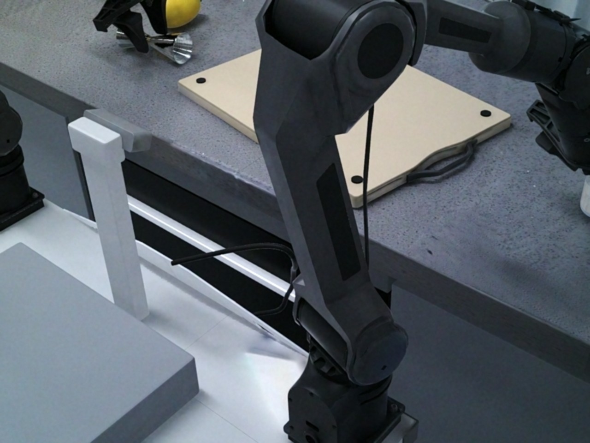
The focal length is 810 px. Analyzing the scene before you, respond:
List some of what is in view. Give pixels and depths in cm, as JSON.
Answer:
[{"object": "silver metal jigger", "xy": [175, 43], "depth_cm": 122.9}]

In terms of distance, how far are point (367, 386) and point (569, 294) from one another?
0.235 meters

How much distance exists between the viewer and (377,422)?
0.763m

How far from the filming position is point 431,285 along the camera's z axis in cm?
85.2

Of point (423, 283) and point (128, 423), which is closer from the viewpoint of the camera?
point (128, 423)

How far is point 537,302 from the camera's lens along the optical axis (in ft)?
2.610

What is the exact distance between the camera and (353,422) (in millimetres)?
734

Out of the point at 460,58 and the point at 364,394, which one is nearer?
the point at 364,394

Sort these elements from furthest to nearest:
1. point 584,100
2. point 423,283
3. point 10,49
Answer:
1. point 10,49
2. point 423,283
3. point 584,100

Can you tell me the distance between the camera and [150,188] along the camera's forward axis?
1185 millimetres

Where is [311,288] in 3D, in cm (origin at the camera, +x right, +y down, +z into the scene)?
(1.4, 5.5, 67.1)

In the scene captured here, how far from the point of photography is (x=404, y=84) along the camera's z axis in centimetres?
111.2

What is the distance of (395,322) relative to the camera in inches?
26.76

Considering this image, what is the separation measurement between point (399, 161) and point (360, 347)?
1.161ft

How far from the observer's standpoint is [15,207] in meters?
1.073

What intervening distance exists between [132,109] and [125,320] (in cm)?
37.3

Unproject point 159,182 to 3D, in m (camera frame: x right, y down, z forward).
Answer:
(-0.195, -0.055, 1.159)

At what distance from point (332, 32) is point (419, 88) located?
0.616m
